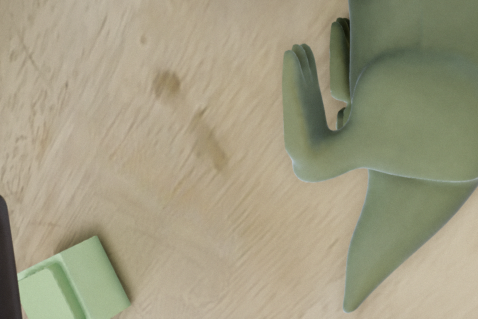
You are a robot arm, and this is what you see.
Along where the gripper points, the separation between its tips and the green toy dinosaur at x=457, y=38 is 0.072 meters.
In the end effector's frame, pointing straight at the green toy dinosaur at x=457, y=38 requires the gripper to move up.
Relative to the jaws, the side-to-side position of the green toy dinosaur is 0.023 meters right.
